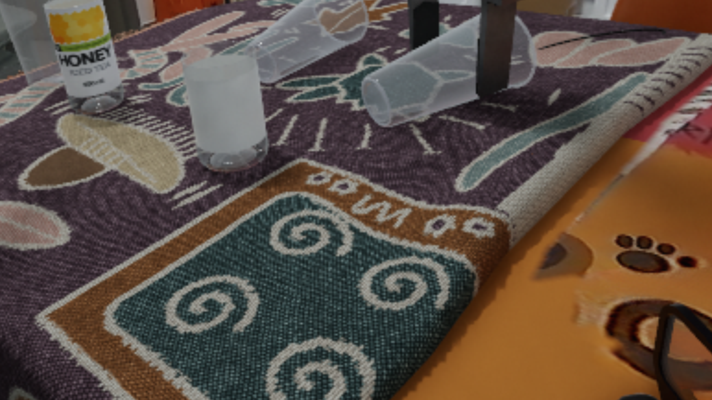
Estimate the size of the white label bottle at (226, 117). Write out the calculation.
True span ≈ 10.9 cm
Edges: (216, 42), (234, 171)
Span in the image = √((234 − 216)² + (171 − 42)²) = 130 px
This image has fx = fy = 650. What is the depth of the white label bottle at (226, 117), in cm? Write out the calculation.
Distance from the camera = focal length × true span ÷ span in the image = 650 × 10.9 ÷ 130 = 54.5 cm
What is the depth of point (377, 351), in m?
0.333
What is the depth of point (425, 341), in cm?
34.0
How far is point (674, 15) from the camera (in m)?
0.845
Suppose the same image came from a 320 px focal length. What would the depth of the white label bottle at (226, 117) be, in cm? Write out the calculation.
Distance from the camera = focal length × true span ÷ span in the image = 320 × 10.9 ÷ 130 = 26.8 cm
